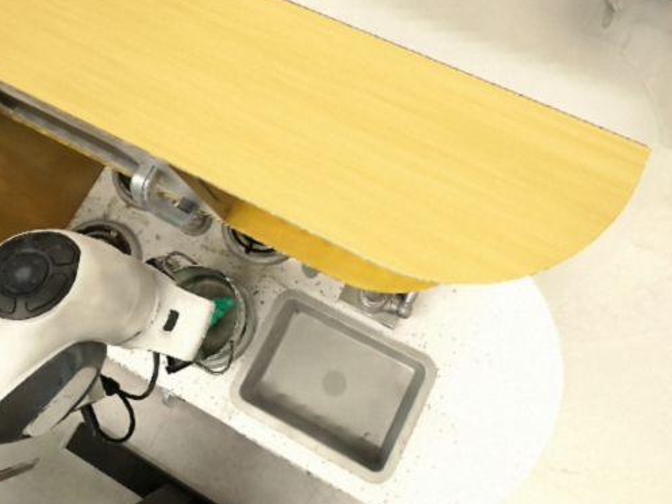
Q1. Which one is deeper in the image, the spot at column 505, row 304 or the spot at column 127, row 395?
A1. spot at column 505, row 304

Q2. Would you say the spot at column 144, row 141 sits under 30in away from the camera? Return a boolean.
A2. True

Q3. how far away is the spot at column 664, row 99 from the camera in this shot
[inches] Round it. Number only.
A3. 55

